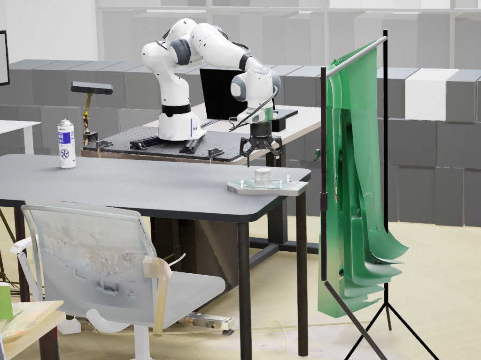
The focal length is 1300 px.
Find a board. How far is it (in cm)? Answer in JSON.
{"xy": [235, 187], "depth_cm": 446.2}
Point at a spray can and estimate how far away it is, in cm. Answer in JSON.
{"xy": [65, 129], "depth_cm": 488.0}
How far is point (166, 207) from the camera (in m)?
4.299
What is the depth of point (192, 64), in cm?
509.4
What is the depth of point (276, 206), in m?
6.182
